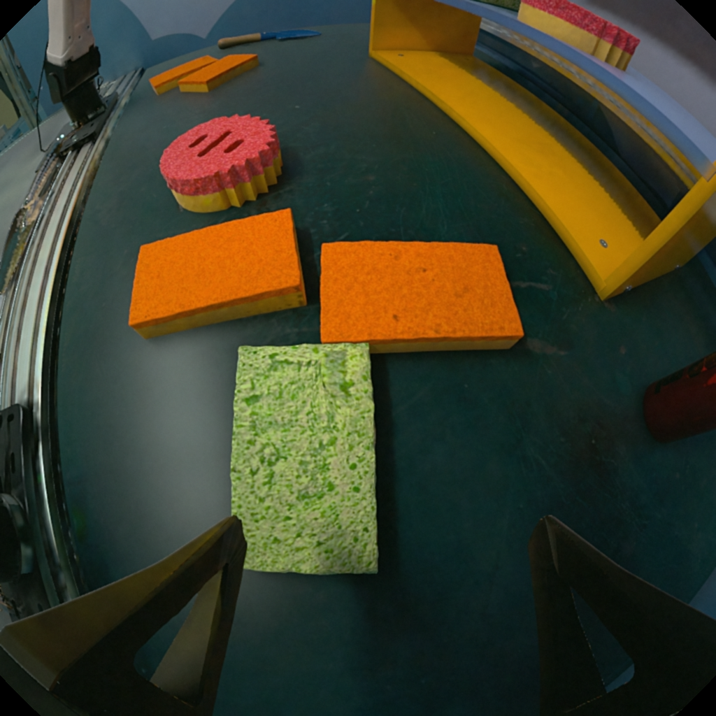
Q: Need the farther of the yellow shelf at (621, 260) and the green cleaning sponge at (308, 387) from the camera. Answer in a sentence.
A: Between the yellow shelf at (621, 260) and the green cleaning sponge at (308, 387), the object deeper in the scene is the yellow shelf.
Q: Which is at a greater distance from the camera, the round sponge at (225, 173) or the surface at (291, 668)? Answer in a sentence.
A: Looking at the round sponge at (225, 173) and the surface at (291, 668), the one further back is the round sponge at (225, 173).
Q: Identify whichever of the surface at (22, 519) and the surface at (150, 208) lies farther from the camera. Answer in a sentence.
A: When the surface at (22, 519) and the surface at (150, 208) are compared by camera distance, the farther is the surface at (150, 208).
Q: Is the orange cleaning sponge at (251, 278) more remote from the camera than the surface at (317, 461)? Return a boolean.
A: true
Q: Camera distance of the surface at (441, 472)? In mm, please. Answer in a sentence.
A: The z-distance from the camera to the surface at (441, 472) is 164 mm.
